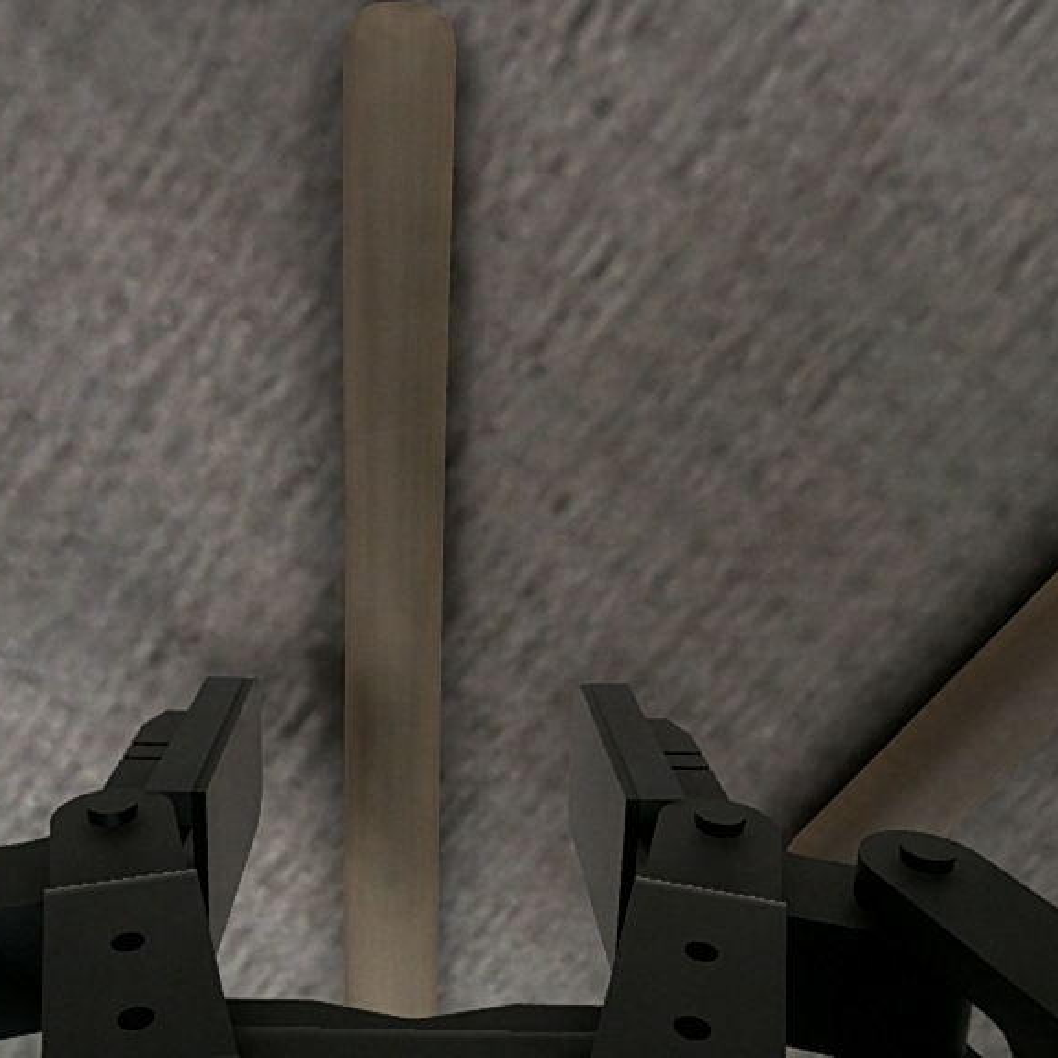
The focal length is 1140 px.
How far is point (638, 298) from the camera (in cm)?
16.9
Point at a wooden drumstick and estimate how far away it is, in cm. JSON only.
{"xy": [388, 566], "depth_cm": 16.3}
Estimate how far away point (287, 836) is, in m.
0.190
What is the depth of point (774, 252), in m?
0.167
